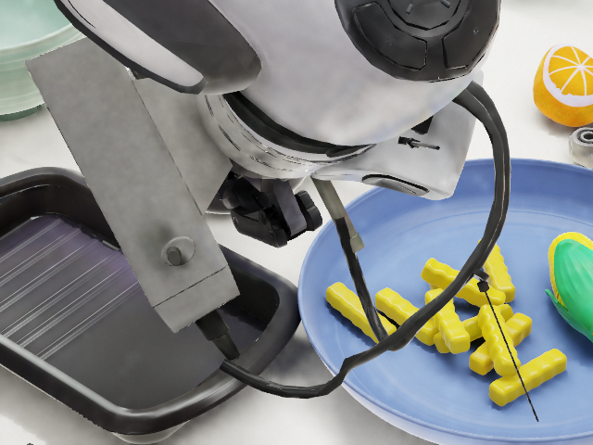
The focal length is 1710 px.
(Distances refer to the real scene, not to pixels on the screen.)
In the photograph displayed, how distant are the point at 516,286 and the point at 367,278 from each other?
0.295 feet

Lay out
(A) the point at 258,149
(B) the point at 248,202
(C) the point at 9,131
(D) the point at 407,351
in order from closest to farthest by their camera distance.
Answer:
(A) the point at 258,149, (B) the point at 248,202, (D) the point at 407,351, (C) the point at 9,131

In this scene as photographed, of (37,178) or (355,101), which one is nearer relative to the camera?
(355,101)

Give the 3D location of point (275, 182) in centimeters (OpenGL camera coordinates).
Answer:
(-1.0, 2.0, -84.3)

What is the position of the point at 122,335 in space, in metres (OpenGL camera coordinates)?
(-0.103, -0.067, -1.015)

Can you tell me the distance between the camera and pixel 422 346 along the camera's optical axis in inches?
38.91

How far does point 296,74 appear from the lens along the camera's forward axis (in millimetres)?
633

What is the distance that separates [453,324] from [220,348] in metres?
0.243

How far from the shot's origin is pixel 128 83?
74.7cm

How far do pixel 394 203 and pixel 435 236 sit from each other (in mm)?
33

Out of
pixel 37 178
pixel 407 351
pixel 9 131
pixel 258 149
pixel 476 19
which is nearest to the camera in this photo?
pixel 476 19

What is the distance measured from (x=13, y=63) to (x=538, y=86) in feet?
1.160

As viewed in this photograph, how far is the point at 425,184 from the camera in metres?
0.759

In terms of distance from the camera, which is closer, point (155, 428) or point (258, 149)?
point (258, 149)

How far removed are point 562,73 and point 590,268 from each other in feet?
0.721

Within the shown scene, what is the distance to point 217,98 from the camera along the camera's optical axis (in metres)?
0.725

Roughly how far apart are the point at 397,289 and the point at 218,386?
0.148 metres

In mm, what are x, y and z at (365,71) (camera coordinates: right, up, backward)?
(24, 53, -604)

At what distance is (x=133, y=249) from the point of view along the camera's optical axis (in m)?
0.748

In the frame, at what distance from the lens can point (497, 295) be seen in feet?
3.288

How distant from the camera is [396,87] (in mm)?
609

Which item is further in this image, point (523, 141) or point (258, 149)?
point (523, 141)

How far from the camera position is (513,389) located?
943 millimetres
